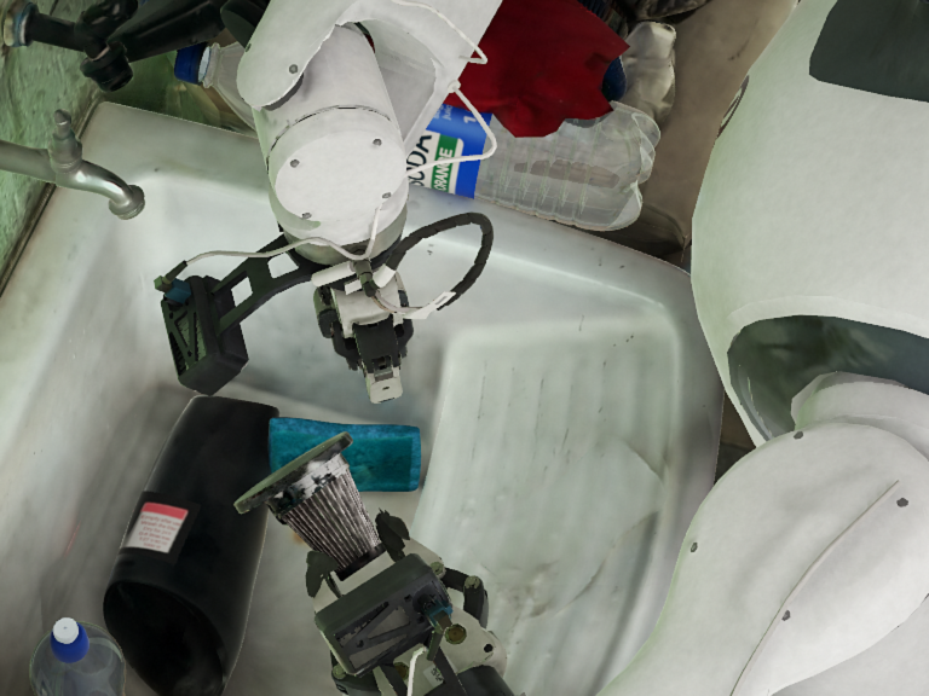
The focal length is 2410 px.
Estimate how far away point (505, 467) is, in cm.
163.5
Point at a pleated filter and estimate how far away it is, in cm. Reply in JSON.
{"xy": [345, 533], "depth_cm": 141.7}
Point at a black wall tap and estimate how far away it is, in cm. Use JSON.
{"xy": [19, 33], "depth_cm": 149.6}
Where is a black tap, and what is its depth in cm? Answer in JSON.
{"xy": [98, 12], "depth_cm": 147.8}
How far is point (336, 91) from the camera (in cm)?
131.1
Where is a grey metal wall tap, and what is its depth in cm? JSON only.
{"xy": [85, 174], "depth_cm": 144.6}
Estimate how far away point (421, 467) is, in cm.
186.3
